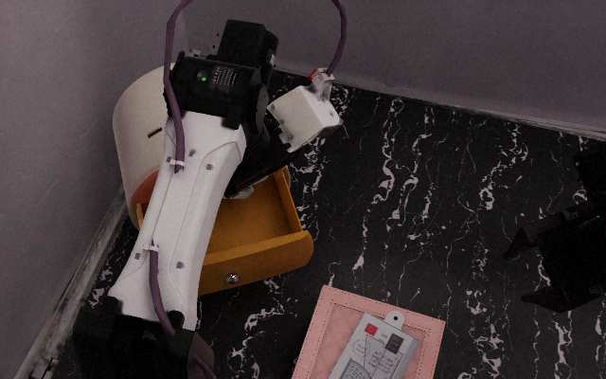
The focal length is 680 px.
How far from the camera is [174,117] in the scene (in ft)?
1.844

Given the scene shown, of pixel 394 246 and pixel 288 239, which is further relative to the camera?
pixel 394 246

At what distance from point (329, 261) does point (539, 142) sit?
450 mm

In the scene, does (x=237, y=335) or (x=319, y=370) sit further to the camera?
(x=237, y=335)

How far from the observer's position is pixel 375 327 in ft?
2.933

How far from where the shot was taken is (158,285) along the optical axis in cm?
50.9

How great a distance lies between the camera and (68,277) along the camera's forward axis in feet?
3.589

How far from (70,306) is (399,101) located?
2.192 feet

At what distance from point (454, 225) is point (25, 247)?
65.7cm

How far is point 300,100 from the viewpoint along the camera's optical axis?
0.759m

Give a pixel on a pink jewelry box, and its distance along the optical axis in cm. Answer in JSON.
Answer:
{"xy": [332, 330], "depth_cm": 89.5}

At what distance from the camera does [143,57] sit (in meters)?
1.152

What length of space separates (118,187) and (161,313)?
0.724 metres

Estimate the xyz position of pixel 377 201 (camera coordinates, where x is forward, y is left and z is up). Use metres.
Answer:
(1.134, -0.124, -0.020)

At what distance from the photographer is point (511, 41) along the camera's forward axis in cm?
112.6

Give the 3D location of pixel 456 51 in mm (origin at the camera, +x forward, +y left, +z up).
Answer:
(1170, -265, 237)

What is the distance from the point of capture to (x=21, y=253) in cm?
94.6

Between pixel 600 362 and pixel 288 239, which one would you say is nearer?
pixel 288 239
